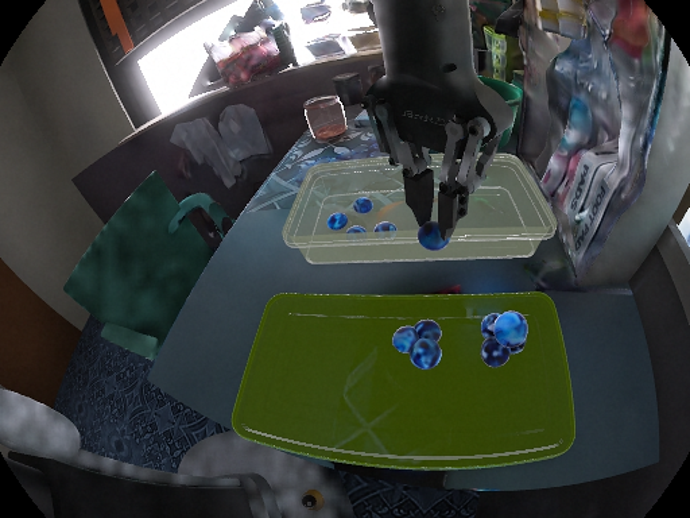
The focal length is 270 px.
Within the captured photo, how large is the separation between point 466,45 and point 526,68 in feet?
1.115

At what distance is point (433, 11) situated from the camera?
0.256 ft

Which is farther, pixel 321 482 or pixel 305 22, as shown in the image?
pixel 305 22

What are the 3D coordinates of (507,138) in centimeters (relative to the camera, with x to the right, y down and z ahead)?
(31.1, -23.1, 42.2)

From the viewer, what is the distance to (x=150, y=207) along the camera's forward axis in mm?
764

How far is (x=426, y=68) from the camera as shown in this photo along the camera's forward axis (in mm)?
101

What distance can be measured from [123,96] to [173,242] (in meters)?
1.117

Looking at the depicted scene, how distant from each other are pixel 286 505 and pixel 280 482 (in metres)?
0.070

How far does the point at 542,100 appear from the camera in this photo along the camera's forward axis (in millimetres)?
306

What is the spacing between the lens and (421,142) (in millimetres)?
148

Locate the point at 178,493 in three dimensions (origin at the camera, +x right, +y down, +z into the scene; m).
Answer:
(-0.277, 0.389, 0.271)

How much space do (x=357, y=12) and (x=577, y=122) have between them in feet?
2.337

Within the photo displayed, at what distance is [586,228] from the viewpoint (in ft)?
0.669

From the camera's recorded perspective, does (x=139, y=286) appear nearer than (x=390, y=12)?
No

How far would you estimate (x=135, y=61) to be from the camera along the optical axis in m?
0.857

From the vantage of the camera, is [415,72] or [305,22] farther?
[305,22]

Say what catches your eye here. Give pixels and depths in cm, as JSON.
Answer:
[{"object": "green chair", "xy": [135, 258], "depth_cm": 71.0}, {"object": "clear jar", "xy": [320, 122], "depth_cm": 54.5}, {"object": "blue ball", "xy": [430, 236], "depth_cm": 20.4}]

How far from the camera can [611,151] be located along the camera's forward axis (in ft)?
0.544
